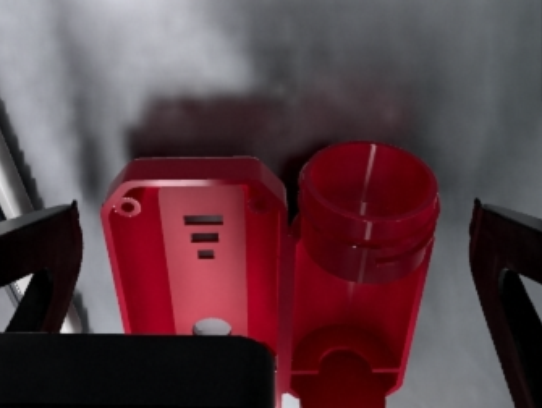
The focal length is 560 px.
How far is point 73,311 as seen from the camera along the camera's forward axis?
165mm

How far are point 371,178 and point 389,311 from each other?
44 mm

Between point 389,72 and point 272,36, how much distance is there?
0.088 feet

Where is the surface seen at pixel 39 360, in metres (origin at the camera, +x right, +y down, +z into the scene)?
(-0.022, 0.014, 0.054)

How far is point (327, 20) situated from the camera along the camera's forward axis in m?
0.114

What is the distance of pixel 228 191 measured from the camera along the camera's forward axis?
0.140 meters

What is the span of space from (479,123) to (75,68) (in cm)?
9.3

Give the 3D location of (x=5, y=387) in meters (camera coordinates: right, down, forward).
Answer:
(-0.023, 0.016, 0.051)

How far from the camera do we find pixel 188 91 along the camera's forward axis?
12.5cm

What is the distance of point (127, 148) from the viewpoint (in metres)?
0.135

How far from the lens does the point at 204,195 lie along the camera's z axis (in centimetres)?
14.0

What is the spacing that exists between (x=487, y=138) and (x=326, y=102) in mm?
40

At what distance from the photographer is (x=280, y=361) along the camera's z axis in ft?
0.515

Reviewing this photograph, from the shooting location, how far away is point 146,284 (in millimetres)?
151

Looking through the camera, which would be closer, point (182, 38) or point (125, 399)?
point (125, 399)

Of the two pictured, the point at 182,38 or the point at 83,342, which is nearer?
the point at 83,342

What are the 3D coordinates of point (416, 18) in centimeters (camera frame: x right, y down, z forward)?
(3.0, -3.9, 11.4)

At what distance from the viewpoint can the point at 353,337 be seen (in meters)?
0.168

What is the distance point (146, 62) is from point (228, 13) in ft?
0.071

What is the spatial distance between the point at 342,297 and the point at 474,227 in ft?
0.151
